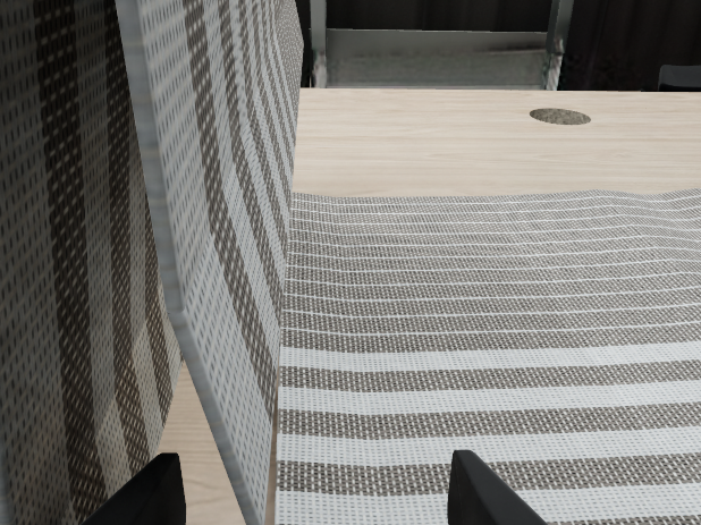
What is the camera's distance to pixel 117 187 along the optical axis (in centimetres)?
9.7

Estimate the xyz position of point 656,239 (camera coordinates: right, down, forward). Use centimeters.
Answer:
(15.5, -1.1, 33.1)

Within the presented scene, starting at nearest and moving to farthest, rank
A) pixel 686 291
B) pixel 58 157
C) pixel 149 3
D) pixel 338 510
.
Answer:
pixel 149 3 < pixel 58 157 < pixel 338 510 < pixel 686 291

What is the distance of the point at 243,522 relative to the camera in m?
0.18

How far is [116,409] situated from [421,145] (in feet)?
1.27

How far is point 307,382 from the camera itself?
0.23 metres

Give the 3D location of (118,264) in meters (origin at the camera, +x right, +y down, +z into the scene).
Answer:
(-0.037, 0.000, 0.103)

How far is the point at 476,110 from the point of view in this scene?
0.56 m

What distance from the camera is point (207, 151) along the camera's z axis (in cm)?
7.1

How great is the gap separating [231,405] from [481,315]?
0.21 meters

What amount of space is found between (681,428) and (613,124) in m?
0.37

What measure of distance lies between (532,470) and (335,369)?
0.248 ft

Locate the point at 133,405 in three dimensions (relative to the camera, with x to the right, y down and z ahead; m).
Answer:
(-0.040, 0.026, 0.120)

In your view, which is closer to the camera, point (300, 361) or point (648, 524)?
point (648, 524)

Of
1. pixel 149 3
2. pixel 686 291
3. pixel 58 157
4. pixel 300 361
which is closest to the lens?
pixel 149 3

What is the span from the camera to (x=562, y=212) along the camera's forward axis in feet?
1.19

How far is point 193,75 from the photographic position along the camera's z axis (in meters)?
0.07

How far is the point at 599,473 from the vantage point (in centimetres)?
19.8

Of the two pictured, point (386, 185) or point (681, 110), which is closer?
point (386, 185)

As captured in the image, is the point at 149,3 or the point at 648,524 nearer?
the point at 149,3

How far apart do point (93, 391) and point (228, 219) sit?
0.04 m

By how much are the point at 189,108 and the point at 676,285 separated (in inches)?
11.10

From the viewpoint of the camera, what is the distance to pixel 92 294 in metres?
0.09
